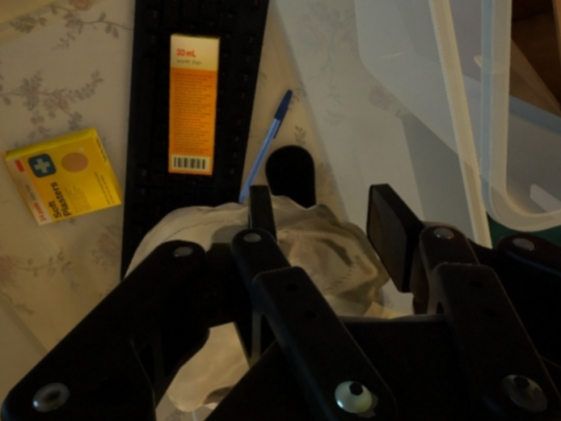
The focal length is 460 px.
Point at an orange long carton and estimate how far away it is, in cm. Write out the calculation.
Pixel: (191, 50)
Endpoints: (188, 173), (195, 34)
Apparent span = √((195 - 188)² + (173 - 34)²) = 139 px
Actual span ≈ 13.4 cm
Distance = focal length · actual span / apparent span = 460 · 13.4 / 139 = 44.3 cm
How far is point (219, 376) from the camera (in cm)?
34.6
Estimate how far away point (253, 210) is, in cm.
14.4
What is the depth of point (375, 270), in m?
0.462
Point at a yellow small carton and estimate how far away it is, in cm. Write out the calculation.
Pixel: (75, 180)
Endpoints: (20, 189), (110, 164)
Apparent span = √((110 - 20)² + (189 - 164)²) = 93 px
Actual span ≈ 9.3 cm
Distance = focal length · actual span / apparent span = 460 · 9.3 / 93 = 46.0 cm
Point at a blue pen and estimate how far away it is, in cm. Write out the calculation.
Pixel: (253, 173)
Endpoints: (241, 204), (291, 89)
Apparent span = √((291 - 241)² + (204 - 89)²) = 125 px
Actual span ≈ 14.6 cm
Distance = focal length · actual span / apparent span = 460 · 14.6 / 125 = 53.7 cm
